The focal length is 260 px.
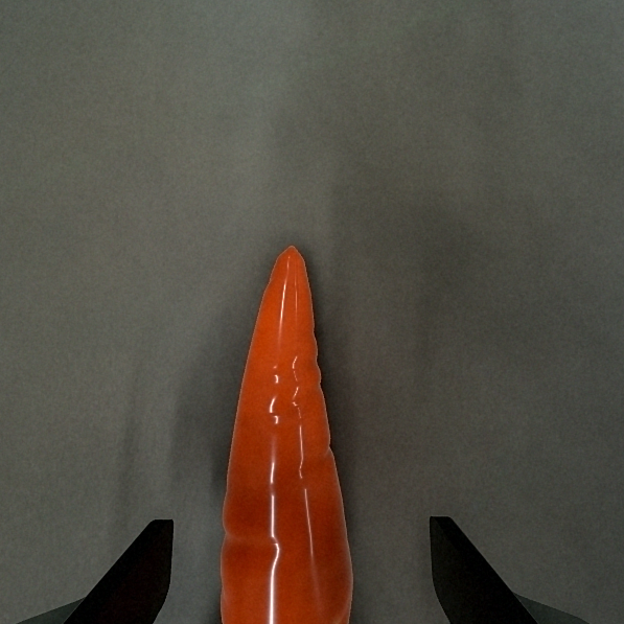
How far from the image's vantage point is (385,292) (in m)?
0.12

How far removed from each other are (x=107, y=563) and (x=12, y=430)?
0.225 feet

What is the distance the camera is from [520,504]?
0.12m

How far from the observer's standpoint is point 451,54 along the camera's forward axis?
0.454 feet

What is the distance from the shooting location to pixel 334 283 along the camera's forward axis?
0.404 ft

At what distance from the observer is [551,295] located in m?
0.13

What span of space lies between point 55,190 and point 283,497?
16.6 cm

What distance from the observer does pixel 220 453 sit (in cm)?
11.4

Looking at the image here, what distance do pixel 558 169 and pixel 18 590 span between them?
303 mm

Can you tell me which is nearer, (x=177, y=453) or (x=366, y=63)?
(x=177, y=453)

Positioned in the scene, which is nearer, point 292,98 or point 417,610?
point 417,610

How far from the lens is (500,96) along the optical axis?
0.449ft

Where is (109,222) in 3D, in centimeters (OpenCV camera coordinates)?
(-9.6, -4.3, 12.2)

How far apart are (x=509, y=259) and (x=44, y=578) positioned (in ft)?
0.79

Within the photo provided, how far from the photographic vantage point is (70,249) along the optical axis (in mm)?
120

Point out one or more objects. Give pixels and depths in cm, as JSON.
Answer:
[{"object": "orange carrot", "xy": [305, 538], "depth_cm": 7.5}]

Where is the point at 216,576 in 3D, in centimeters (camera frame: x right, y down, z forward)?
(-3.9, 10.7, 10.9)

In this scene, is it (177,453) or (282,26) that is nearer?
(177,453)
